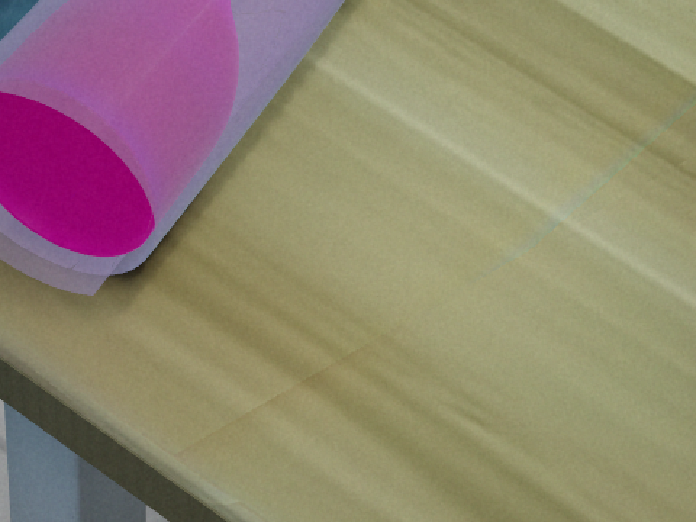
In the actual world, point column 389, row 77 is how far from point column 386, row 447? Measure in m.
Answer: 0.18 m
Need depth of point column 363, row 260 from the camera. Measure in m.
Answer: 1.39 m
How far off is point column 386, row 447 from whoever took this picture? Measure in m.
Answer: 1.33 m
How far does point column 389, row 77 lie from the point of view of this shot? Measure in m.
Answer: 1.45 m
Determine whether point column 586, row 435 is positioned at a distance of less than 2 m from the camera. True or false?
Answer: True
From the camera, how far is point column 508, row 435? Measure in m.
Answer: 1.33 m
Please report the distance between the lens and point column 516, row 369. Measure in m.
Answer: 1.35 m
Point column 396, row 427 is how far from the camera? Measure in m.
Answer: 1.33 m
